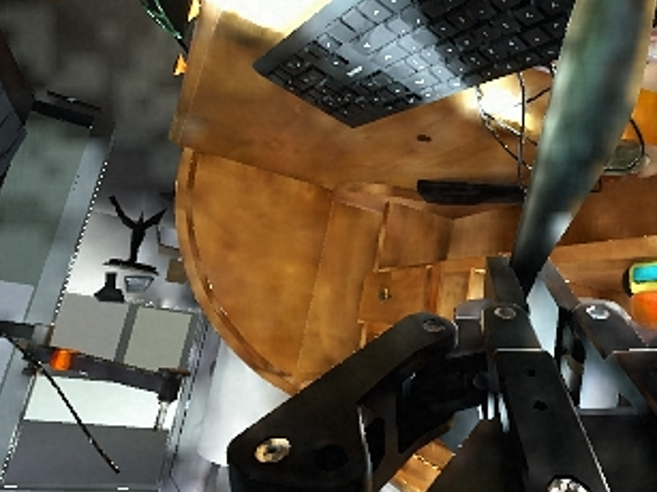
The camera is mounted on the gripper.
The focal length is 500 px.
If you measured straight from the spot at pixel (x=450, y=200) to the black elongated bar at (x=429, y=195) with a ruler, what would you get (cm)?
3.6 centimetres.

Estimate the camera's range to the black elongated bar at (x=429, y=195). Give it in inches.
30.5 inches.

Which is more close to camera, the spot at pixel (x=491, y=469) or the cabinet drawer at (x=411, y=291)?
The spot at pixel (x=491, y=469).

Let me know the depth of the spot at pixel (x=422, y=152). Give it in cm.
67.5 centimetres.

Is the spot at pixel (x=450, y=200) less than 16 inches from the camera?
No.

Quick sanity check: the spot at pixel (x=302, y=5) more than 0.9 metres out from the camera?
No.

